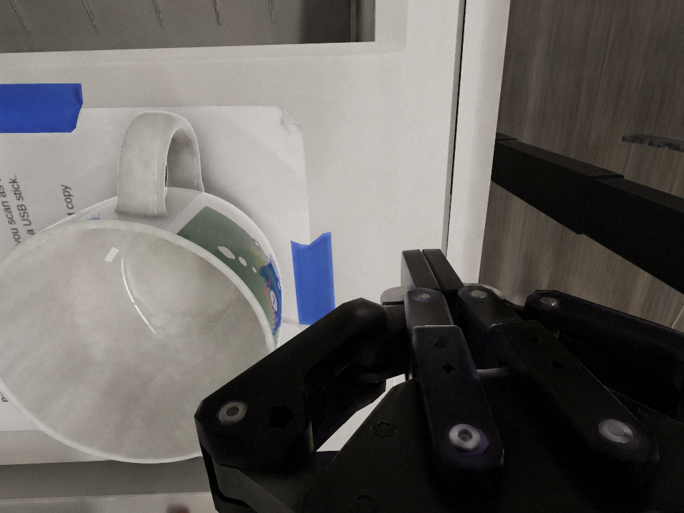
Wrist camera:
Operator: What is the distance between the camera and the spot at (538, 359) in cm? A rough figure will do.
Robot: 9 cm
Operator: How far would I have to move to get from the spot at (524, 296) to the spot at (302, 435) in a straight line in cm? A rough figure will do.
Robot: 147 cm
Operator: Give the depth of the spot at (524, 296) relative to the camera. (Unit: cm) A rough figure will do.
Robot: 141 cm
